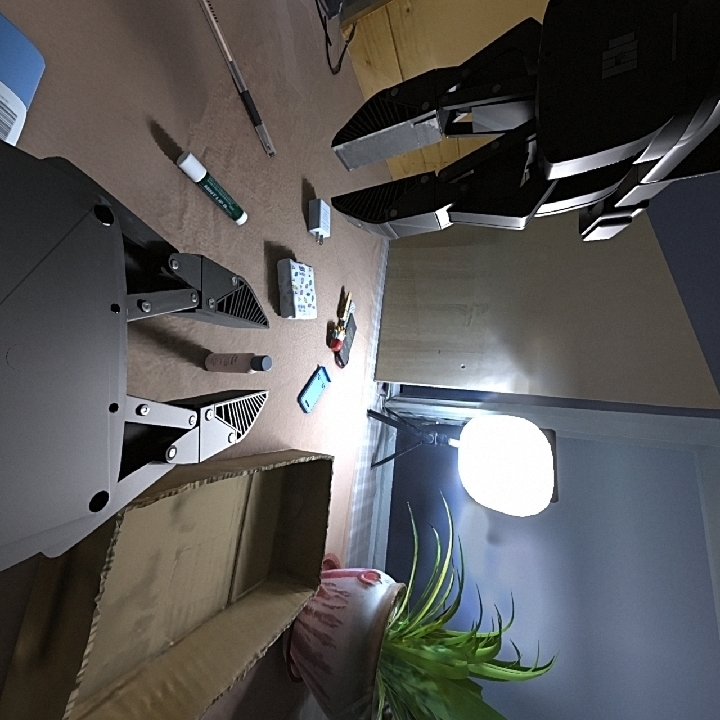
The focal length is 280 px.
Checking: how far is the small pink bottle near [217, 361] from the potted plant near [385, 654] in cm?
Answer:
~44.1 cm
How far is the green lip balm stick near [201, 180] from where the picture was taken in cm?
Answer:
~26.6 cm
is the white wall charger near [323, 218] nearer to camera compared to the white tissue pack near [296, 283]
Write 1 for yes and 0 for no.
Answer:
0
